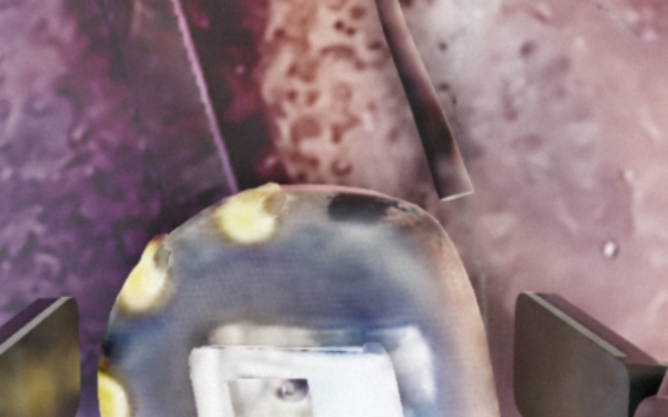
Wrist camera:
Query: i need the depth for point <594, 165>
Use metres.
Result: 0.138 metres
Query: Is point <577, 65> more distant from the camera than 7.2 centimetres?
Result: Yes
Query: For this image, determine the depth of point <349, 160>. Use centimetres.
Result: 13.4 centimetres
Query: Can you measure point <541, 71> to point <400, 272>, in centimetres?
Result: 5.9 centimetres
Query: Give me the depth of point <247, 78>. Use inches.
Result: 5.2 inches
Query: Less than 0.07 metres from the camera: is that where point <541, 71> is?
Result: No
